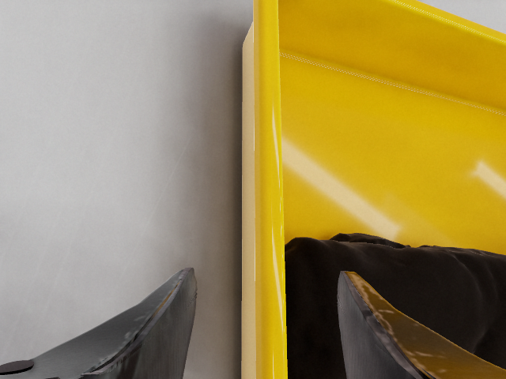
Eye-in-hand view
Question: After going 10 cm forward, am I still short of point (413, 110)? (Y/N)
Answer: Y

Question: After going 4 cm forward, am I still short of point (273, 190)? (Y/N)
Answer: Y

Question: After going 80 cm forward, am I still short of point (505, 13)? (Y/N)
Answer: N

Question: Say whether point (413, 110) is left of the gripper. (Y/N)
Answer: N

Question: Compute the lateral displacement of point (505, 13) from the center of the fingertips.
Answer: 236 mm to the right

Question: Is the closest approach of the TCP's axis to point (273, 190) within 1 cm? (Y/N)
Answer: N

